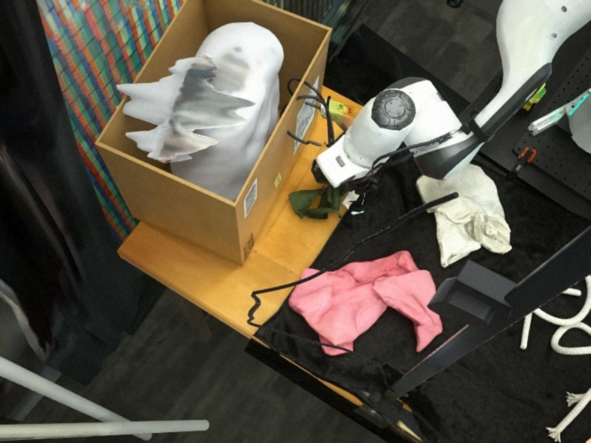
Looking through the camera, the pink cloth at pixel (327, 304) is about 1.17 m away.
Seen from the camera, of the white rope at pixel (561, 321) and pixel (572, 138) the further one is pixel (572, 138).
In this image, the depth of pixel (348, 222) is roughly 1.28 m.
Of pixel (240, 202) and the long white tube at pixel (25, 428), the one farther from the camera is the long white tube at pixel (25, 428).
